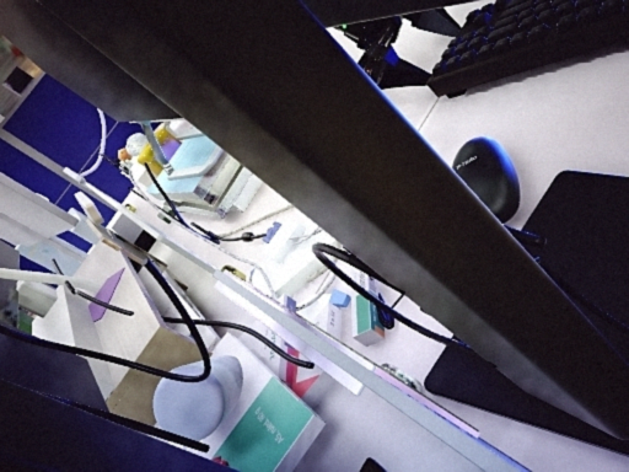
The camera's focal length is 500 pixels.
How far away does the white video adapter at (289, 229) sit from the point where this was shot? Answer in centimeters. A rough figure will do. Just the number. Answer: 63
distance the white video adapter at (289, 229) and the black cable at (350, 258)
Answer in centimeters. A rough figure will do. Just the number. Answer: 37
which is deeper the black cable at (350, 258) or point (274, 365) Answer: point (274, 365)
